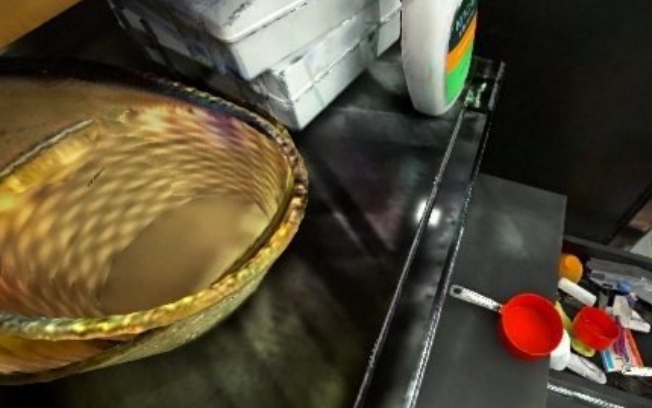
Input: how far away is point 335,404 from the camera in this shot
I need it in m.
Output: About 0.240 metres.
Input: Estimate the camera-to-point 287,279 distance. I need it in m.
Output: 0.297 metres.
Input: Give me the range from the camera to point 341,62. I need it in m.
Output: 0.385 metres, roughly.
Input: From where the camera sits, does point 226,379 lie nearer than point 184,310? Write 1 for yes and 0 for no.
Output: 0
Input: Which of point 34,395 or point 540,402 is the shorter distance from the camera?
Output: Point 34,395 is in front.
